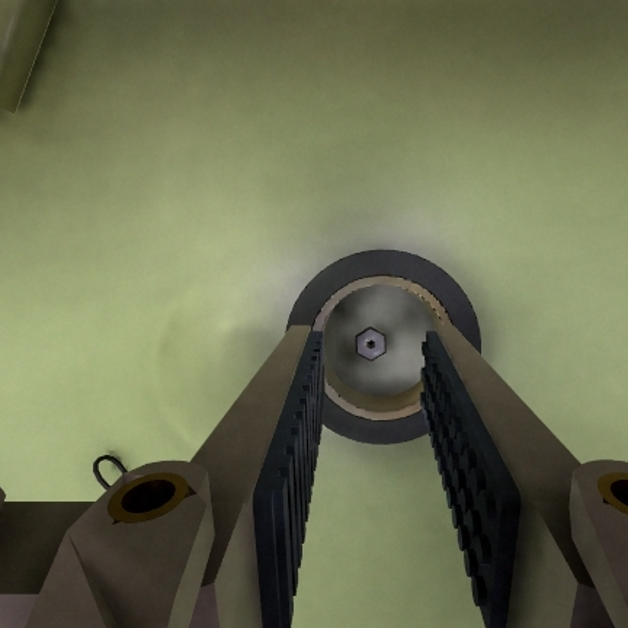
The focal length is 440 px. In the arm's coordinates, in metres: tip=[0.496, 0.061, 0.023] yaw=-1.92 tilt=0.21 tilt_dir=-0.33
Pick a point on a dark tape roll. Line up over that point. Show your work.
Dark tape roll: pixel (439, 303)
Spot straight below the gripper: (369, 342)
Gap right in the image ≈ 0.020 m
Gap up in the image ≈ 0.014 m
Image right, in the arm's axes = (cos(yaw), sin(yaw)) = (cos(-1.92), sin(-1.92)) = (-0.342, -0.940)
Image up, in the arm's axes = (-sin(yaw), cos(yaw)) = (0.940, -0.342)
Move = gap right × image right + gap up × image up = 0.020 × (-0.342, -0.940) + 0.014 × (0.940, -0.342) = (0.006, -0.024) m
Goal = tip + move = (0.496, 0.061) + (0.006, -0.024) = (0.502, 0.037) m
Length of the move = √(0.006² + (-0.024)²) = 0.025 m
Lined up already (within 0.02 m)? 0.025 ≥ 0.02, so no
